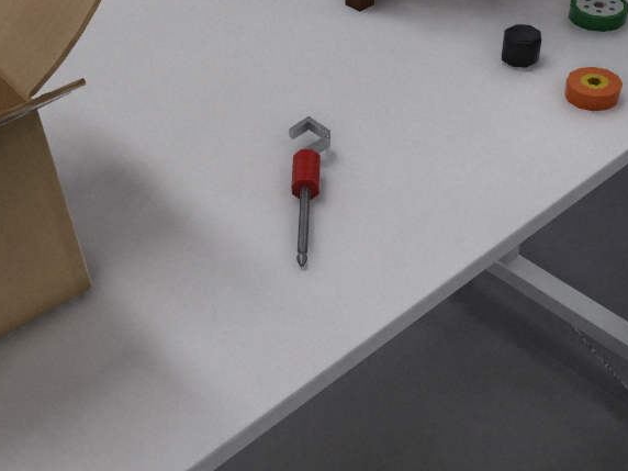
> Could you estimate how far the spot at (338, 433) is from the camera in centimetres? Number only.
133
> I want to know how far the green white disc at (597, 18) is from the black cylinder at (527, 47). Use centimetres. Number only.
7
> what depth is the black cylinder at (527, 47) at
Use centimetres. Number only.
55
